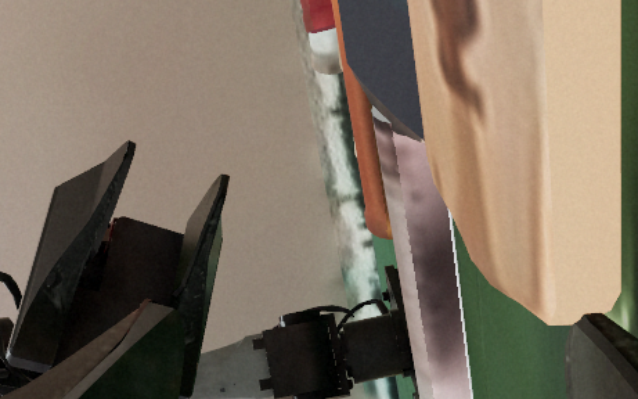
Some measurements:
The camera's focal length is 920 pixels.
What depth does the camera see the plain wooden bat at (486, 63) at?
It's about 0.249 m away.

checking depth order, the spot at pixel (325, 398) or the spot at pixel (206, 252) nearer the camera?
The spot at pixel (206, 252), I think.

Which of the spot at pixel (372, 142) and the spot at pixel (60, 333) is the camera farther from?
The spot at pixel (372, 142) is the more distant one.

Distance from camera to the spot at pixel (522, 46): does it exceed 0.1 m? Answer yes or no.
Yes

